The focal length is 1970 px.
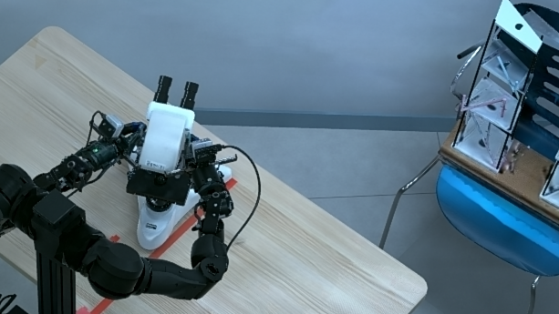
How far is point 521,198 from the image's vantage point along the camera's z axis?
5.140m

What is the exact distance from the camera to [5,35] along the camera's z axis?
5.450 m

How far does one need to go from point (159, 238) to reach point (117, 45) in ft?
3.439

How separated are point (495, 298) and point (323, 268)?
1.019 metres

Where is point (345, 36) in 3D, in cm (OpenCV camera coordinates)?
(18.3, -33.5, 548.3)

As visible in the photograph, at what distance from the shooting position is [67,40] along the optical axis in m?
4.972

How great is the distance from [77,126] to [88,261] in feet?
2.869

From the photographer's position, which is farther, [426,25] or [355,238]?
[426,25]

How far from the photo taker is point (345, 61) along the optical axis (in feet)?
18.279

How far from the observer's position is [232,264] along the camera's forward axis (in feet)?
15.134

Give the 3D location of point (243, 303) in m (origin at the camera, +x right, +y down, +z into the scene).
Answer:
(-0.084, 0.339, 4.552)

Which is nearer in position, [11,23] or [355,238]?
[355,238]

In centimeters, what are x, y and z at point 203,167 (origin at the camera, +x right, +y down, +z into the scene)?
(-16.7, 2.2, 433.8)

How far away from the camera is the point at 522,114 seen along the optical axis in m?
5.386

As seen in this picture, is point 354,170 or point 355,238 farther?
point 354,170

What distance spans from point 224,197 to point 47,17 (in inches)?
51.08

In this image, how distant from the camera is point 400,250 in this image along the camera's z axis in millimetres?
5576

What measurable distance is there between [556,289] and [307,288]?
118.4 centimetres

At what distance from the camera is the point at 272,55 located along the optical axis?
5.542 m

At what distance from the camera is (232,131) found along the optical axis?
5779mm

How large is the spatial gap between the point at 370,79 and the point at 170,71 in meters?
0.575
